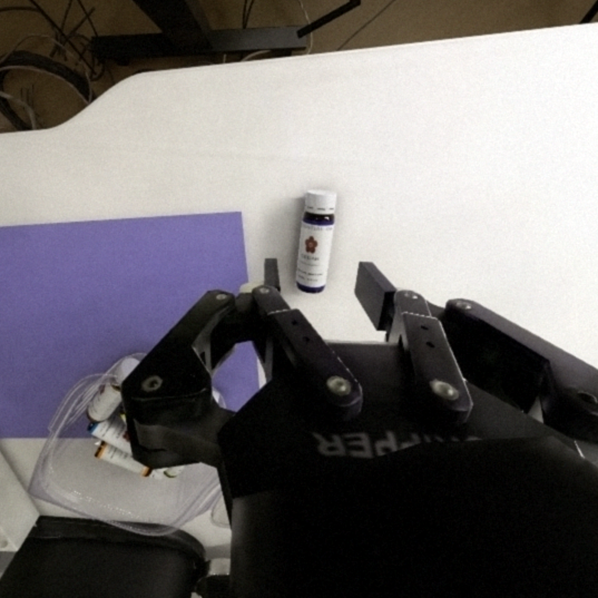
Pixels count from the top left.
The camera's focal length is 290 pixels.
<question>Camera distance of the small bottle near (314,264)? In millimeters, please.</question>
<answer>Somewhere near 219 mm.</answer>
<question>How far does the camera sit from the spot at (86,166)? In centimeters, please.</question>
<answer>Maybe 17.8 cm.</answer>
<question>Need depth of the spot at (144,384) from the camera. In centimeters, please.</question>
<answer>Roughly 7.5 cm from the viewpoint.</answer>
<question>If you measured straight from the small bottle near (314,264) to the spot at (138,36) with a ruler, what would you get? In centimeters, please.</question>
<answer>Looks like 83.9 cm.</answer>
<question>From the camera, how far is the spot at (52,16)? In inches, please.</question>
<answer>Estimated at 21.6 in.</answer>
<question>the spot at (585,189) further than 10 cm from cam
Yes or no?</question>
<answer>yes</answer>
